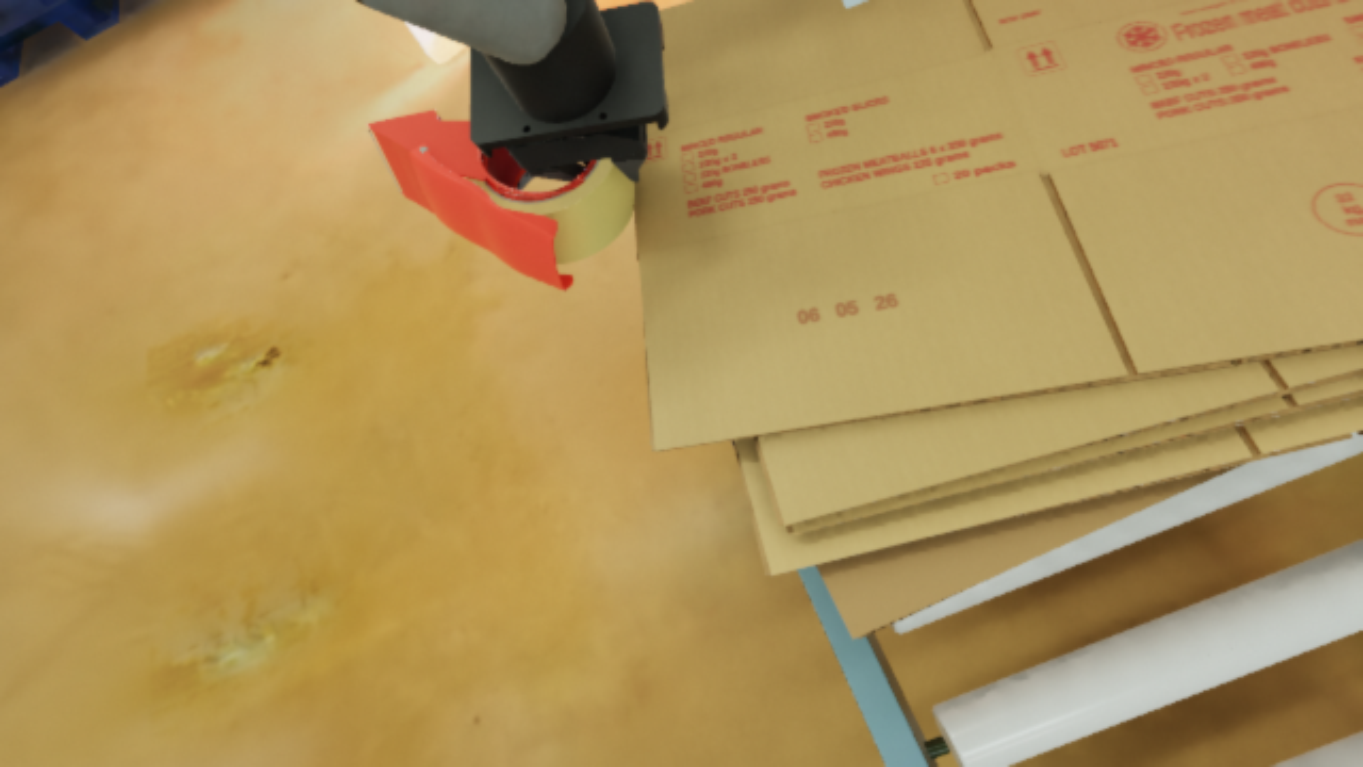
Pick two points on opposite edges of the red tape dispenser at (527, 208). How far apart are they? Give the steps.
Actual size: about 16.3 cm
Opposite edges: (390, 171), (621, 234)
Size in pixels = sqrt((621 - 390)^2 + (234 - 171)^2) = 239 px
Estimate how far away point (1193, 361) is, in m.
0.28
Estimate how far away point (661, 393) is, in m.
0.33
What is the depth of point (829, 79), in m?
0.40
